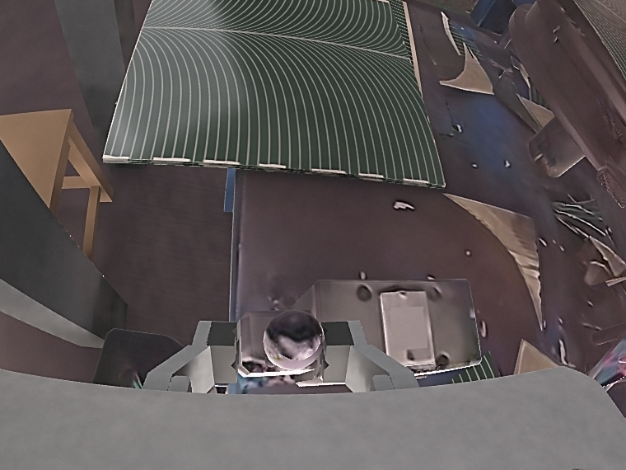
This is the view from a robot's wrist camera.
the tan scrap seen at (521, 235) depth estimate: 43.6 cm
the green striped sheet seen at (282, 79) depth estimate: 42.4 cm
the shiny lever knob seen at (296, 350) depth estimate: 12.1 cm
